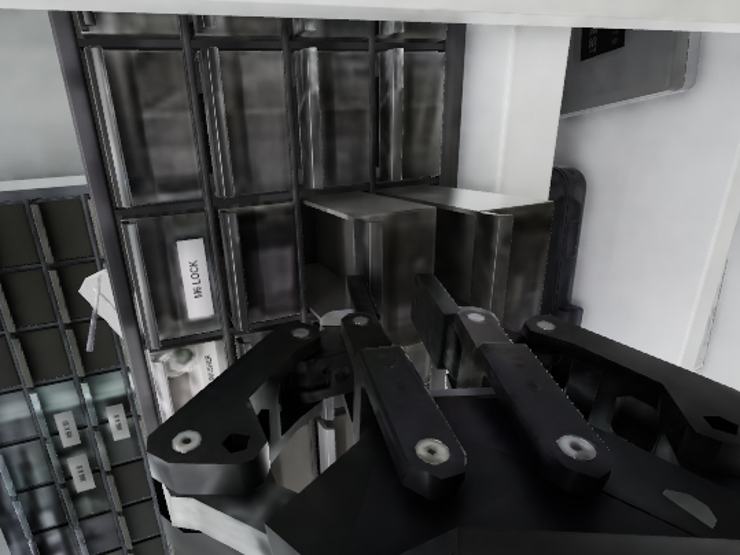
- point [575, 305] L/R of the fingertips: right
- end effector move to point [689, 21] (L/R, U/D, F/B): right 15.8 cm, up 11.0 cm, forward 8.3 cm
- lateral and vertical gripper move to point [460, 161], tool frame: right 6.2 cm, up 4.1 cm
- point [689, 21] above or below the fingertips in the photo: above
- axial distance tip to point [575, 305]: 26.1 cm
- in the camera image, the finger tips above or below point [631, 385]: above
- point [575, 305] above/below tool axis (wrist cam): down 13.5 cm
